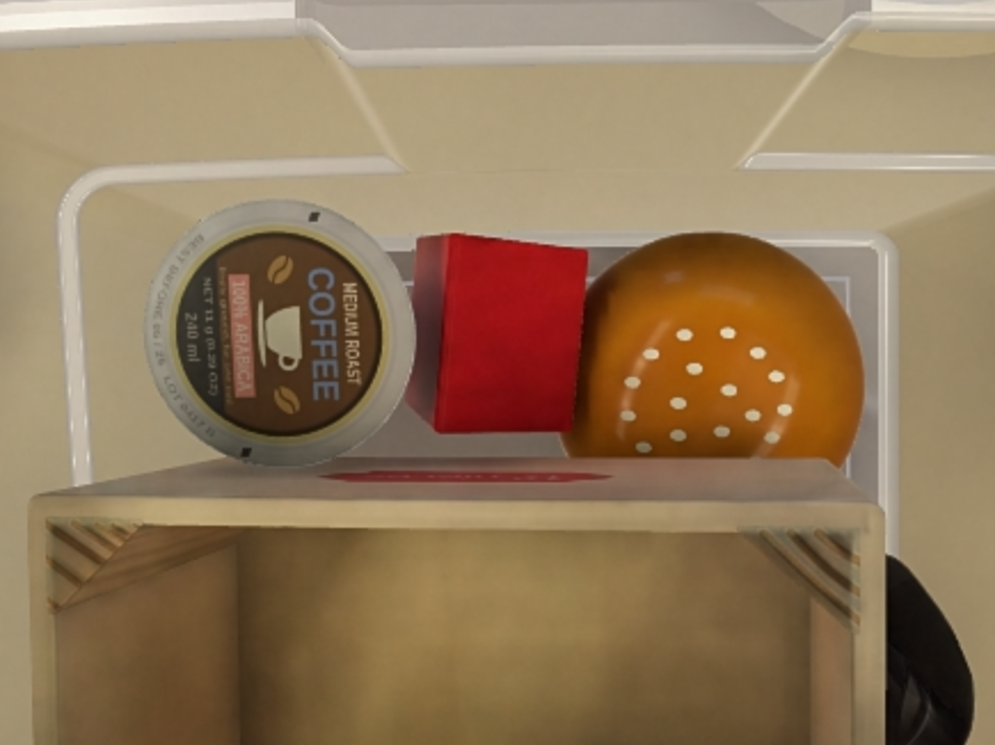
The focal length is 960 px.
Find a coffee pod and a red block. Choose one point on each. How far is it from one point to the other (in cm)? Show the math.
Coffee pod: pixel (259, 343), depth ~ 18.0 cm
Red block: pixel (515, 373), depth ~ 19.7 cm
Difference in the image plane ~ 4.8 cm
Depth difference = 19.7 - 18.0 = 1.7 cm
Distance = sqrt(difference in the image plane**2 + depth difference**2) = sqrt(4.8**2 + 1.7**2) = 5.1 cm
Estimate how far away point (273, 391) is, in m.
0.181
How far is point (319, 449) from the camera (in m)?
0.183
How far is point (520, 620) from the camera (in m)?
0.200
